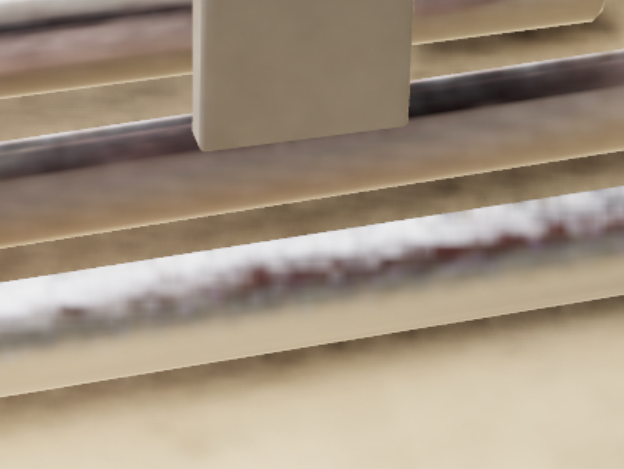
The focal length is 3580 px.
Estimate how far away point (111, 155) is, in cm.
41.7
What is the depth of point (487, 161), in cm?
43.1
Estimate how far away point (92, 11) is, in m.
0.446
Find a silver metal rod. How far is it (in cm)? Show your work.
Location: (376, 285)
Opposite edges: (211, 250), (229, 359)
Size in pixels = √((229 - 211)² + (359 - 250)²) = 110 px
True size ≈ 1.2 cm
Depth = focal length · true size / size in pixels = 3580 · 1.2 / 110 = 39.1 cm
